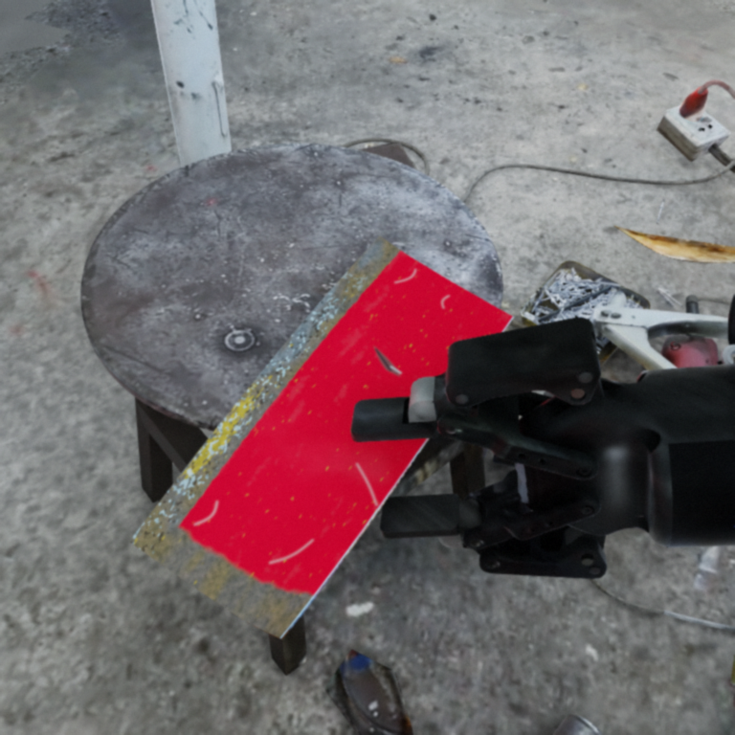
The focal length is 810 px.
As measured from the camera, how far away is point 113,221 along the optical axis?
48.8 centimetres

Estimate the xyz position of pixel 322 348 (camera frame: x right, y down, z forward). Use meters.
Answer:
(-0.023, -0.009, 0.414)

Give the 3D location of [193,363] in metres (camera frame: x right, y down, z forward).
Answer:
(-0.089, -0.002, 0.419)

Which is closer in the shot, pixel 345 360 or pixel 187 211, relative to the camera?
pixel 345 360

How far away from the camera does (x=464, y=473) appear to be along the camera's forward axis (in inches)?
23.99

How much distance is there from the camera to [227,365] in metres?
0.418

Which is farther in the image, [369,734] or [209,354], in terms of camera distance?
[369,734]

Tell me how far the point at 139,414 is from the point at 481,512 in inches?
11.74

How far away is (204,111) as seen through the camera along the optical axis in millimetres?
697

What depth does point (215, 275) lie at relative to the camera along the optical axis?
18.13 inches

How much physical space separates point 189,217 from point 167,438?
0.152m

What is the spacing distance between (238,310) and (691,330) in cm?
49.4

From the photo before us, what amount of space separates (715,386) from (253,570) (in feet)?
0.685

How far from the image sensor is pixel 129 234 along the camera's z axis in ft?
1.576

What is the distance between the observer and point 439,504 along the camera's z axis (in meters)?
0.393

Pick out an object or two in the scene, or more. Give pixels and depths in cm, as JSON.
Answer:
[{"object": "white socket box", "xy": [685, 131], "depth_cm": 95.1}, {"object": "red rectangular panel", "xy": [380, 328], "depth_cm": 42.6}, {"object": "yellow brown scrap", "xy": [679, 252], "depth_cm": 89.8}]

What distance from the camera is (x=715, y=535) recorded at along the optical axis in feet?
1.054

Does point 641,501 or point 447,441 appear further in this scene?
point 447,441
